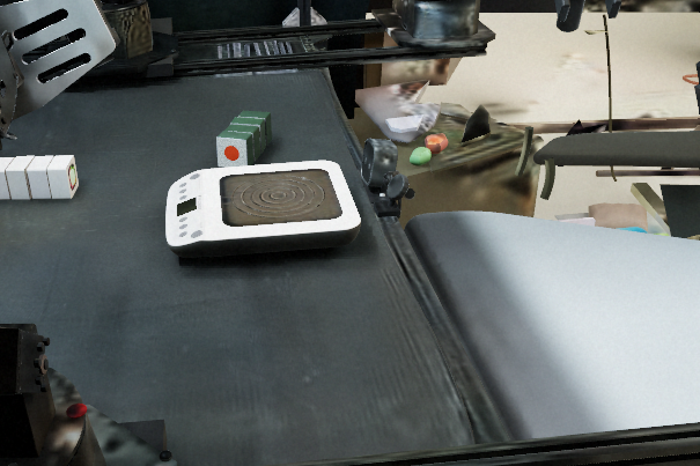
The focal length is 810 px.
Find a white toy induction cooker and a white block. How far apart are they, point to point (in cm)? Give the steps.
White toy induction cooker: pixel (233, 206), depth ≈ 78.3 cm
White block: pixel (64, 174), depth ≈ 87.5 cm
Difference across the image ≈ 18.9 cm
Depth difference = 87.5 − 78.3 = 9.2 cm
Distance = √(difference across the image² + depth difference²) = √(18.9² + 9.2²) = 21.0 cm
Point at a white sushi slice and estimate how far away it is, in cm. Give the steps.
Pixel: (35, 180)
Opposite edges: (38, 198), (40, 156)
Size in pixels = √((40 − 38)² + (198 − 156)²) = 42 px
Actual size ≈ 4.8 cm
Distance = focal length × actual size ÷ size in pixels = 810 × 4.8 ÷ 42 = 92.6 cm
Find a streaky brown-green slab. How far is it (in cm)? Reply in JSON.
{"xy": [487, 146], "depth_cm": 139.4}
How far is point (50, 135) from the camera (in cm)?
105.7
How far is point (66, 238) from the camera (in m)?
0.813
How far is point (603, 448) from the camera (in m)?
0.506
